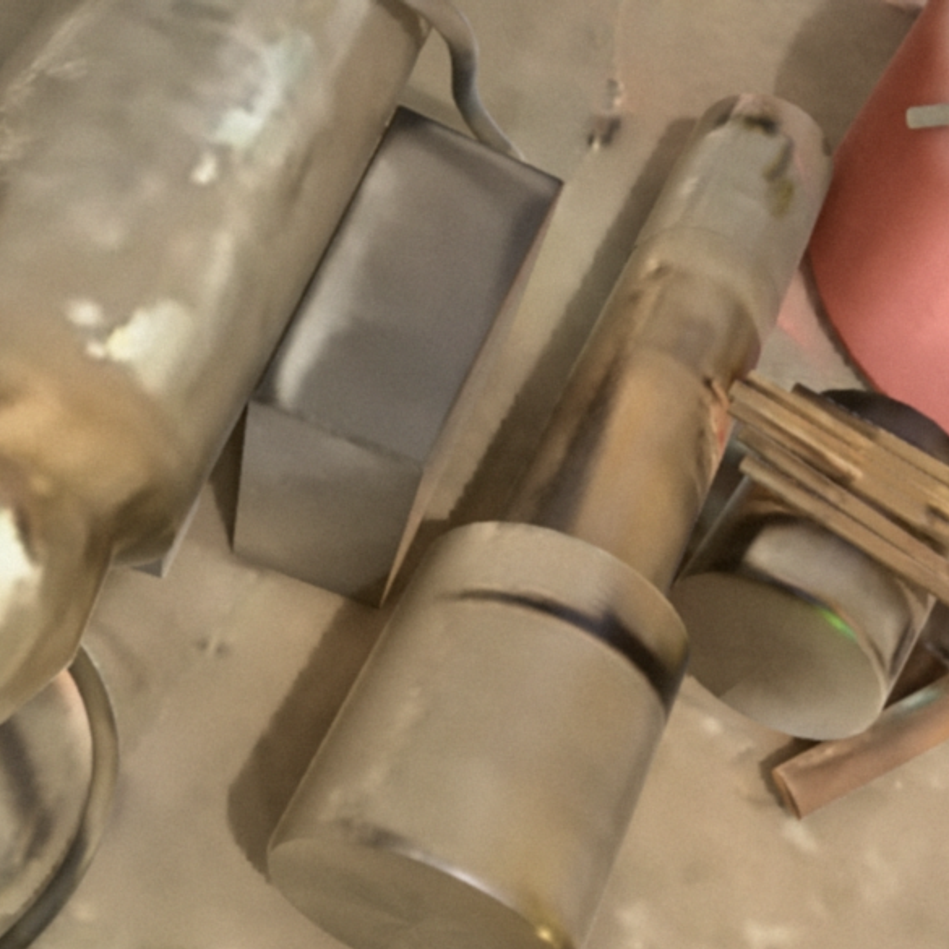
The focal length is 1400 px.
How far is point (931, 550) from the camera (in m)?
0.756
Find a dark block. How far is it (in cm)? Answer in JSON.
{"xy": [343, 461], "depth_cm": 66.5}
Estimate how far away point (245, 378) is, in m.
0.621
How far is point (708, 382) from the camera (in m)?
0.798
